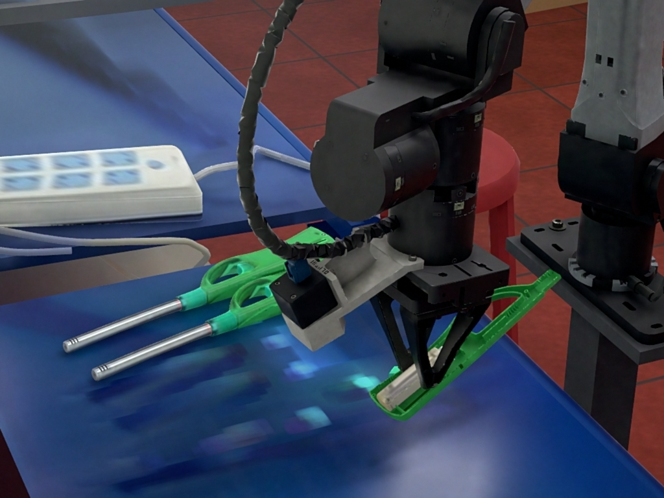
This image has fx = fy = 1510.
Distance of point (484, 182) from camera < 100 centimetres? (Y/N)
N
The white power strip at (92, 190) is how far from the camera? Give it in cm. Digits only.
136.1
How far does the translucent gas tank at (397, 386) lie from the point of view of this shot? Give it in cm. Digits only.
104.9
What's nearer the camera in this picture, point (165, 216) or the green lighter at (104, 371)?
green lighter at (104, 371)
Tell me the distance from the viewpoint to point (613, 55). Give it in cm. Digits only.
113.6
please estimate depth for point (184, 185)
Give it in cm. Digits only.
137.3
Tell me how far into the scene point (65, 345) sits, measured from the camera. Give it in cm. Digits only.
117.0
Measure the straight-line distance from the white power strip at (92, 190) to the translucent gas tank at (397, 386). Give it in cm. Digits only.
43.3
